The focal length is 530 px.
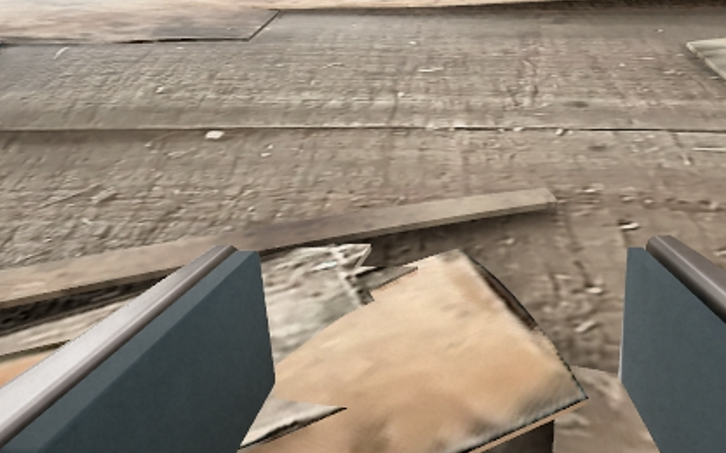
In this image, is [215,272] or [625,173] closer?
[215,272]

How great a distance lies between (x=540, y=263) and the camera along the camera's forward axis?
205 millimetres

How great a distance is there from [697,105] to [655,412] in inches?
11.53

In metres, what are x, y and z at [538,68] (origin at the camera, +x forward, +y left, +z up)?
(0.338, -0.116, 0.103)

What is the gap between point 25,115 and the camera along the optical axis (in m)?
0.353

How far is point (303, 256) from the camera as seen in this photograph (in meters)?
0.196

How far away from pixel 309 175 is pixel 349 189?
1.01 inches

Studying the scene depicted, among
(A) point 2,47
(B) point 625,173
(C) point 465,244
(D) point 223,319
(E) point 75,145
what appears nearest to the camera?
(D) point 223,319

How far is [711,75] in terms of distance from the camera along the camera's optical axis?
1.029ft

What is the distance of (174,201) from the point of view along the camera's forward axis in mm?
276

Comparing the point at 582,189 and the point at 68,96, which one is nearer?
the point at 582,189

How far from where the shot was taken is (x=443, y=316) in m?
0.160

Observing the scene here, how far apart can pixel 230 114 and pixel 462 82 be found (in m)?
0.141

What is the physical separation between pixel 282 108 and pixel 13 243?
0.148m

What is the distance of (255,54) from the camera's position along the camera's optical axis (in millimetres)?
383

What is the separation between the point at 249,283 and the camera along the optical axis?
0.074 meters

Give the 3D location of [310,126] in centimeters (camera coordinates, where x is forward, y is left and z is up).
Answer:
(30.9, 2.8, 5.7)
